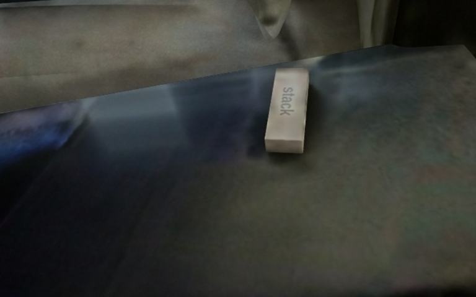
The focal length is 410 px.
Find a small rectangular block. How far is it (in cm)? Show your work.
Location: (288, 120)
Opposite edges: (269, 108), (306, 111)
Size in the image = sqrt((306 - 269)^2 + (111 - 108)^2) = 37 px
Real size ≈ 2.6 cm
Distance = focal length * real size / size in the image = 410 * 2.6 / 37 = 28.8 cm
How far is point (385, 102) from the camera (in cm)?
30.5
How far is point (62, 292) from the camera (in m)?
0.239
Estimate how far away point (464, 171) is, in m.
0.257
